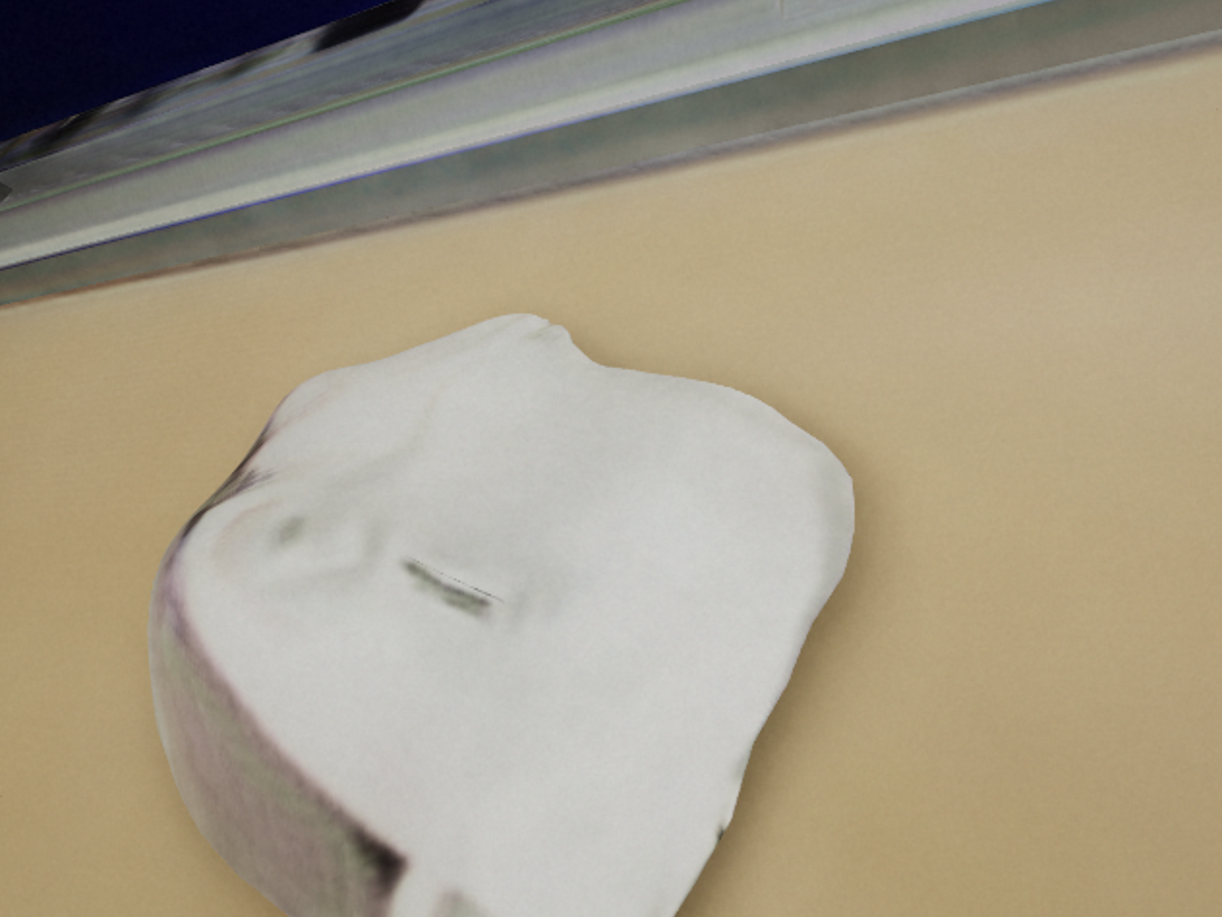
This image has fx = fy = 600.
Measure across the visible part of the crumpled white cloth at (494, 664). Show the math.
Actual size ≈ 14.5 cm
Edge pixels: (183, 522), (742, 778)
Apparent size = √((742 − 183)² + (778 − 522)²) = 615 px
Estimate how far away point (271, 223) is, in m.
0.40
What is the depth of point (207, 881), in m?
0.15
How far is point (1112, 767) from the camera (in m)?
0.12
